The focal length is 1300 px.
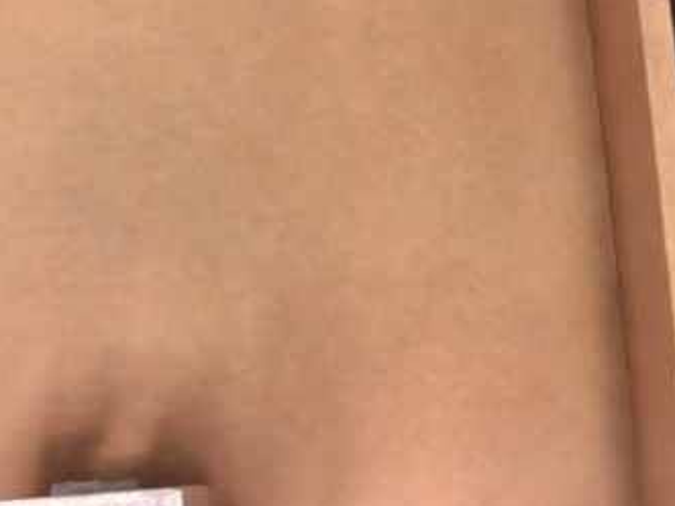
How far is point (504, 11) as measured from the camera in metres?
0.256

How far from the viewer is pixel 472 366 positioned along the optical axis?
0.244 meters

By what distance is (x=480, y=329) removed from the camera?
0.245m

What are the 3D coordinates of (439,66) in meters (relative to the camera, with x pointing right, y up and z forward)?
(0.020, 0.037, 0.254)

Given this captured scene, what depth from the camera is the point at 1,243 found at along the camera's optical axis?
253 millimetres

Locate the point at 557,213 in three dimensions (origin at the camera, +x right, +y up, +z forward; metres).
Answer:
(0.043, 0.008, 0.248)

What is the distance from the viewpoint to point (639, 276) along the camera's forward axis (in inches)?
8.94

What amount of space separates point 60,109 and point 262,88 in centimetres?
3.9

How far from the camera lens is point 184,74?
10.10 inches

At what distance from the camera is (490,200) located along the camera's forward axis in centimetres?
24.9

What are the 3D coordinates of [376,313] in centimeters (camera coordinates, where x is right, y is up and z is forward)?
(0.7, -1.1, 24.7)

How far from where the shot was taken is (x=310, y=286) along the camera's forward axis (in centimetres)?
24.8

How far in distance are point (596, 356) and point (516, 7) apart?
7.1 cm

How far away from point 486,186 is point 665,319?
0.174ft

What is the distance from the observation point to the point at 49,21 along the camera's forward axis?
260 mm
